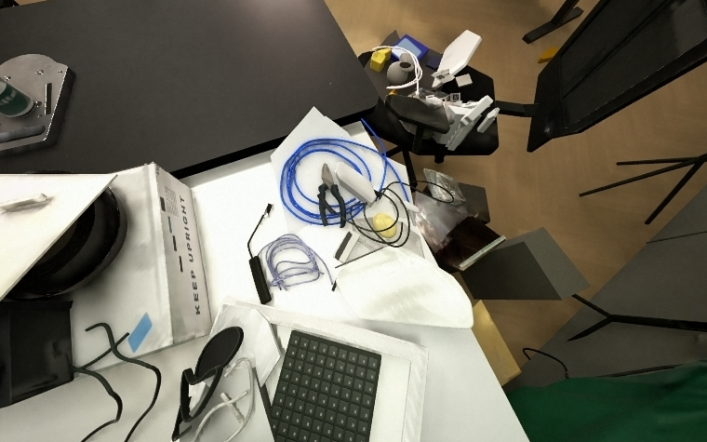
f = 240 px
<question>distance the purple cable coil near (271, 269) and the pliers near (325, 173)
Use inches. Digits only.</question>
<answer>9.9</answer>
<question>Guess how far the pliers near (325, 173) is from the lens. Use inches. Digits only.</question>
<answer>22.6</answer>
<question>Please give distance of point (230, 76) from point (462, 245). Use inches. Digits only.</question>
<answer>33.3</answer>
